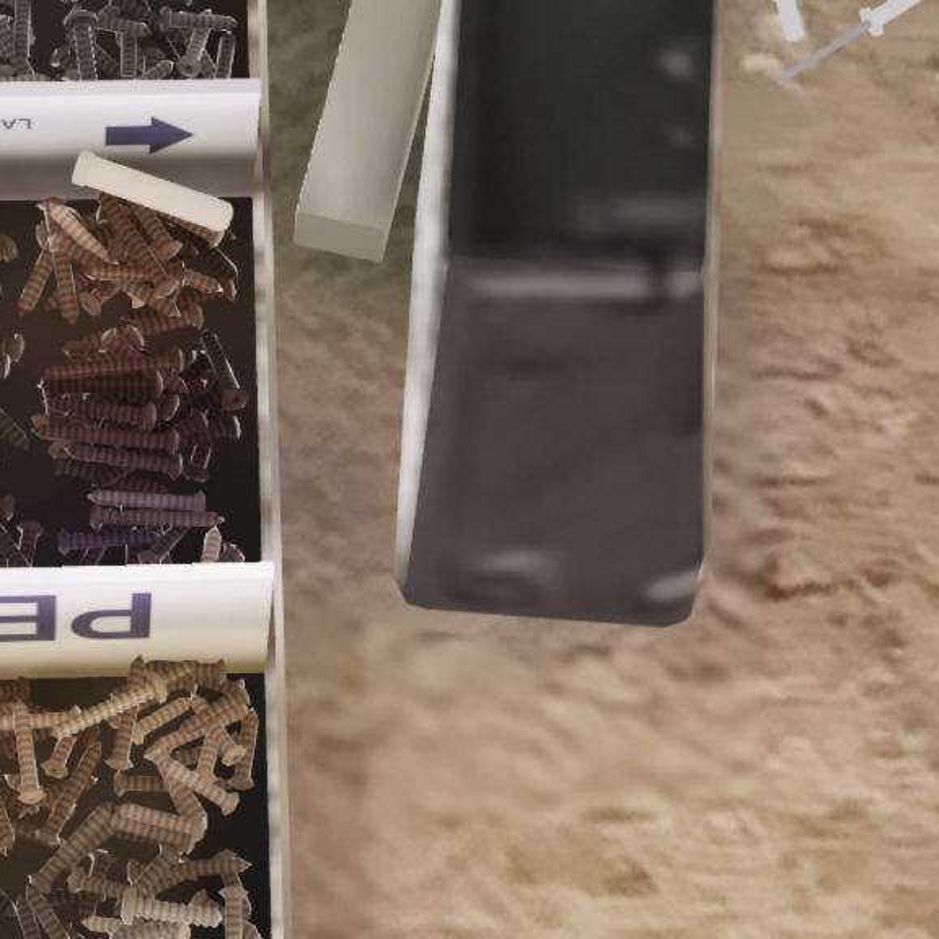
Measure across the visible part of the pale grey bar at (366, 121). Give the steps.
True span: about 1.9 cm
Edge pixels: (323, 110), (413, 134)
Apparent span = sqrt((413 - 323)^2 + (134 - 110)^2) = 93 px
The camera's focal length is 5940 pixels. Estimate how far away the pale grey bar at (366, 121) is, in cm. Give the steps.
Depth = focal length * true span / apparent span = 5940 * 1.9 / 93 = 121.4 cm
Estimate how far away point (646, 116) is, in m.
1.07
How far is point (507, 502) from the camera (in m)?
1.12
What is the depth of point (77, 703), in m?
1.15
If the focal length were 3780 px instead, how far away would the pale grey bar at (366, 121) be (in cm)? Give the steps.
Depth = focal length * true span / apparent span = 3780 * 1.9 / 93 = 77.2 cm
